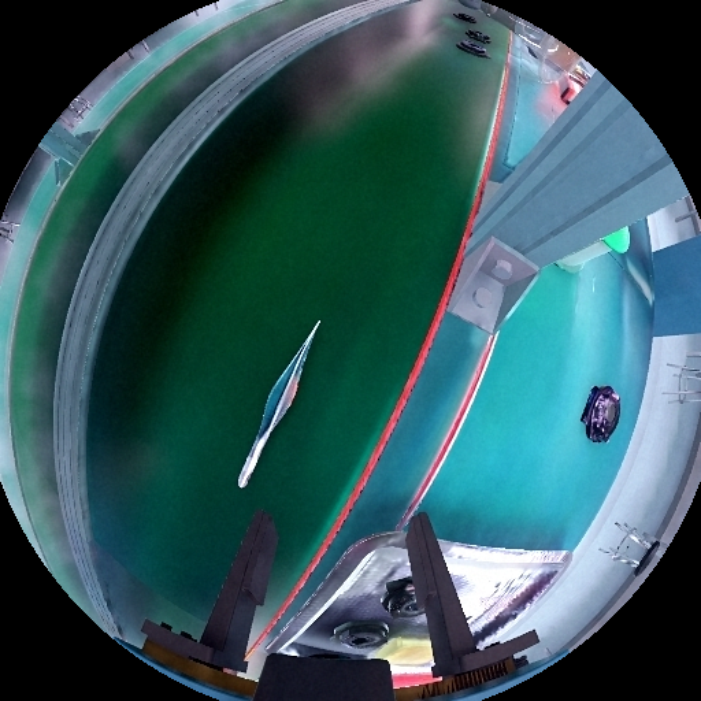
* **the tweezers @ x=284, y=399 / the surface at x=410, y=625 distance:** 9.9 inches
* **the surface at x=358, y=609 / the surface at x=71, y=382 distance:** 13.1 inches
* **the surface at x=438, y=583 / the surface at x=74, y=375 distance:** 12.2 inches
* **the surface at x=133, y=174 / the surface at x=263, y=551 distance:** 12.6 inches
